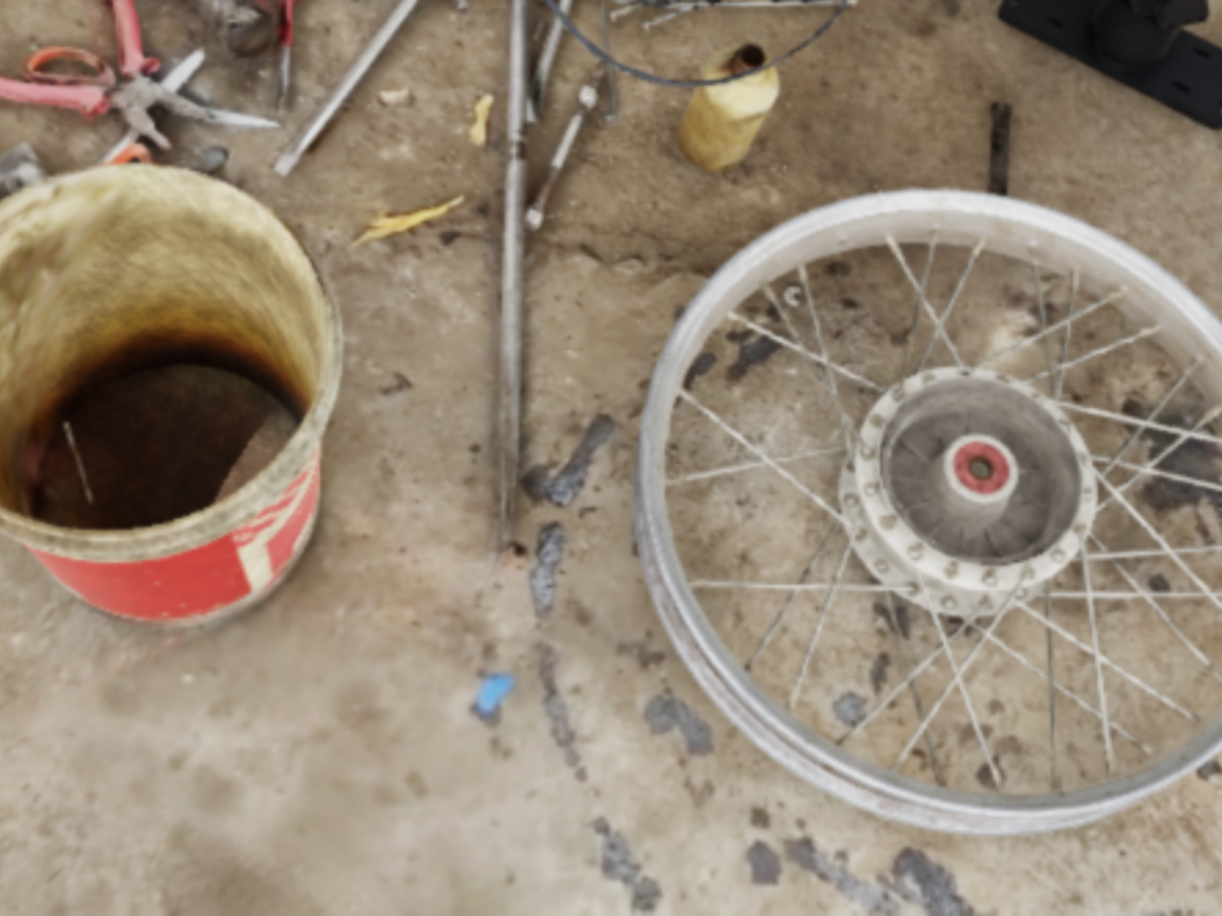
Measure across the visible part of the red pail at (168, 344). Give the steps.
True size ≈ 21.9 cm
Endpoints: (12, 537), (275, 214)
Size in pixels = √((275 - 12)² + (537 - 214)²) = 417 px
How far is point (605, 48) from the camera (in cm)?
121.0
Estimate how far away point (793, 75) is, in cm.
121.2
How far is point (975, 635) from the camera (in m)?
1.007
